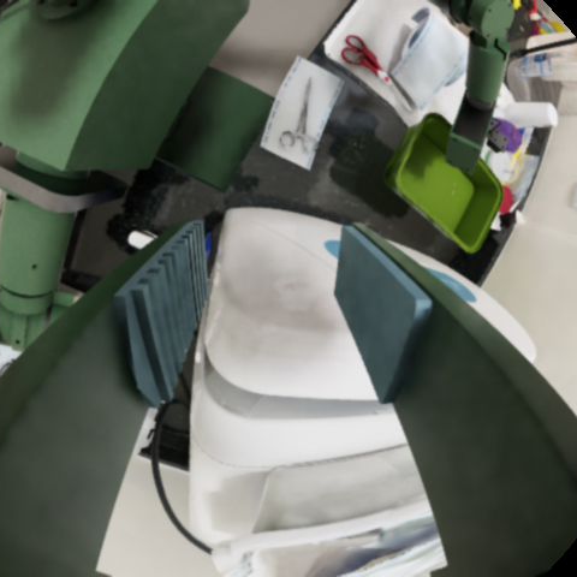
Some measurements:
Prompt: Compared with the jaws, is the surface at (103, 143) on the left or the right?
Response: Left

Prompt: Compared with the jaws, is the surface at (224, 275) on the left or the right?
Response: Left

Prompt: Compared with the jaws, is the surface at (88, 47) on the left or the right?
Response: Left

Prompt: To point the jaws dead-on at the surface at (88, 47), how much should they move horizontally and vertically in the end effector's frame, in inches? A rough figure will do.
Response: Left 5 inches, up 5 inches

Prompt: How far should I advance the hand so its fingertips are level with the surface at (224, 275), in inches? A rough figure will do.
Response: 3 inches

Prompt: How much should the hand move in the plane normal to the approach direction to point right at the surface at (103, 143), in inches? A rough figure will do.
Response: Left 5 inches, up 2 inches

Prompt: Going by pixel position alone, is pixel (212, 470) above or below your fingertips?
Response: Below

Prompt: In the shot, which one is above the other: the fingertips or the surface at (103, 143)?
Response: The surface at (103, 143)

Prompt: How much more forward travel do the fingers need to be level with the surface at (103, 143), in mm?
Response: 131 millimetres

